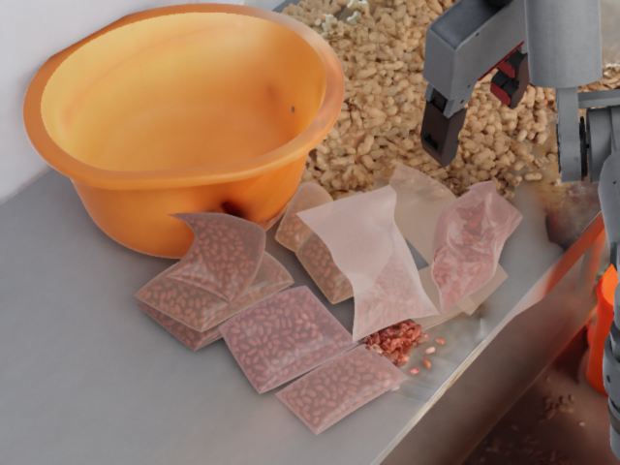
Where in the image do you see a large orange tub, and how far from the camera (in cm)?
(159,135), 178.7 cm

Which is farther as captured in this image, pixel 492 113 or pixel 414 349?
pixel 492 113

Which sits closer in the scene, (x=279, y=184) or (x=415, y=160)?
(x=279, y=184)

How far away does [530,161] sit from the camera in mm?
1693

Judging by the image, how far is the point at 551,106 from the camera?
1.776m

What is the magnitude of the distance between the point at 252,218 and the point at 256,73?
0.339m

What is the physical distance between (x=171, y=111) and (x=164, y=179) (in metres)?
0.448

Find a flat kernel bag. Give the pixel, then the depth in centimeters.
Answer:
(309,396), 140.0 centimeters

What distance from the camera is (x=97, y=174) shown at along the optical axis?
140.5cm

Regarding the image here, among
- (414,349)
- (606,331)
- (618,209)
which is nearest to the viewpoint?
(618,209)

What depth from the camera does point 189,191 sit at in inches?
56.63

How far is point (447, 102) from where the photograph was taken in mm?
1212

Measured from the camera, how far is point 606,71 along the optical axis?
1.828m

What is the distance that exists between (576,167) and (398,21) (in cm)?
80.5

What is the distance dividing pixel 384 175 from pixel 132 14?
0.511 metres

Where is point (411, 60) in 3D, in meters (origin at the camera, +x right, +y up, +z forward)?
(0.179, 0.304, 1.796)

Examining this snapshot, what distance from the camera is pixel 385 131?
1.704 metres

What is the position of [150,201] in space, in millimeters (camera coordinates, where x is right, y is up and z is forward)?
(-228, 44, 1456)

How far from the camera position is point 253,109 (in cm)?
178.1

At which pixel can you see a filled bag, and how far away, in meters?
[224,265], 1.432 meters
